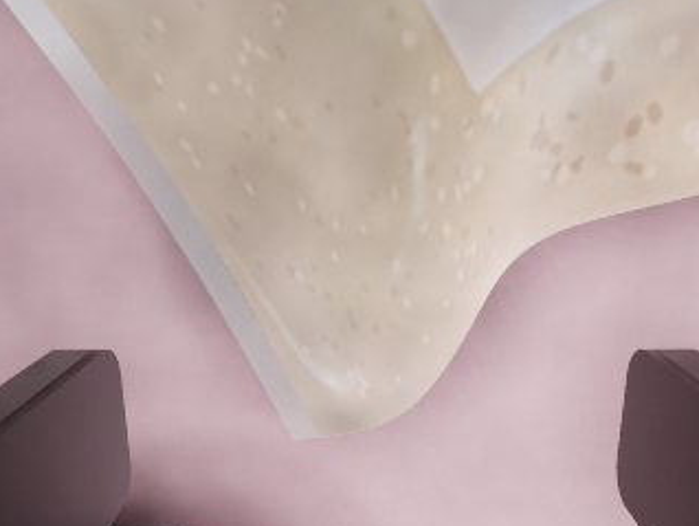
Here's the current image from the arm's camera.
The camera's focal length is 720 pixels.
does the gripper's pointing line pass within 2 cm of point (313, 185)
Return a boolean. False
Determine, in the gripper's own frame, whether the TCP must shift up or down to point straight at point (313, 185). Up
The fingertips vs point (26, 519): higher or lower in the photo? Higher
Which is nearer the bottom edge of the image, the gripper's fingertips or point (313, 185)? The gripper's fingertips
